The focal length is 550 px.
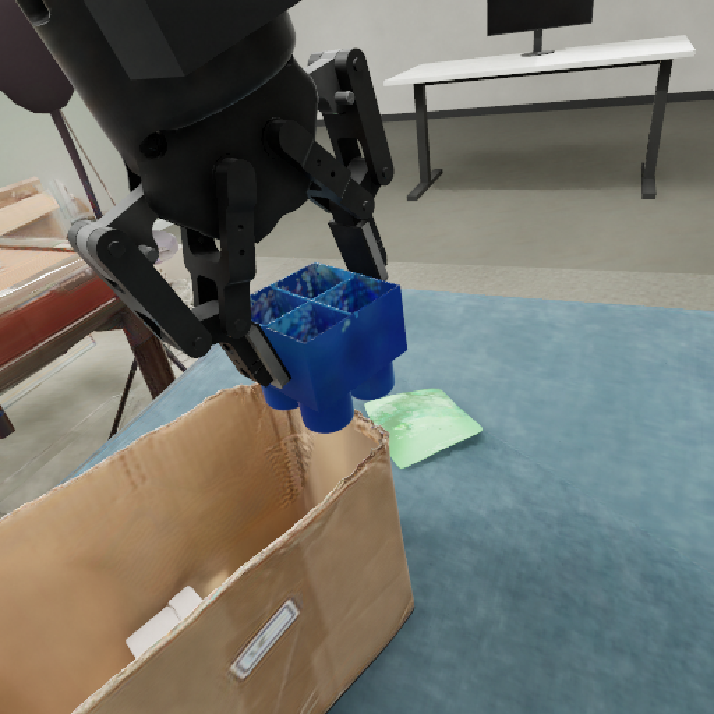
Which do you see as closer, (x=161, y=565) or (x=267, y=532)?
(x=161, y=565)

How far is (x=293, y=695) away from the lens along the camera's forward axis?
0.989ft

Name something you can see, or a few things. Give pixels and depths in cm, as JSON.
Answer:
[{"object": "blue square block", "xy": [331, 346], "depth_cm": 24.3}, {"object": "green packet", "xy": [424, 417], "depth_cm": 53.8}]

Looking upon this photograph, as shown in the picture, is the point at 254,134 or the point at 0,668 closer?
the point at 254,134

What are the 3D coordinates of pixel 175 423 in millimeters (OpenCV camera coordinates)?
(-114, 41, 342)

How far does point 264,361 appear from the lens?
239 millimetres

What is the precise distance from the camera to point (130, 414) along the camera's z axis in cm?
198.1

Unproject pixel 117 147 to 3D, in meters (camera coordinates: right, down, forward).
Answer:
(-0.079, -0.070, 0.182)

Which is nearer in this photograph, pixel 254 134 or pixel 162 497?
pixel 254 134

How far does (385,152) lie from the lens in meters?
0.251

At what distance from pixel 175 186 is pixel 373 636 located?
0.292 m

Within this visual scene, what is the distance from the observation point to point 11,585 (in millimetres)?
300

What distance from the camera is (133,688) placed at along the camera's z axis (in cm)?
21.3

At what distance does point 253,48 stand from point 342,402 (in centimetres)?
15.4

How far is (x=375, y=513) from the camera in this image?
0.304 m

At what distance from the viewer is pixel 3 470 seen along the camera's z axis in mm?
1807

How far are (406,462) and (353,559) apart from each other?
0.206 meters

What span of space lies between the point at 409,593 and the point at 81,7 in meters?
0.348
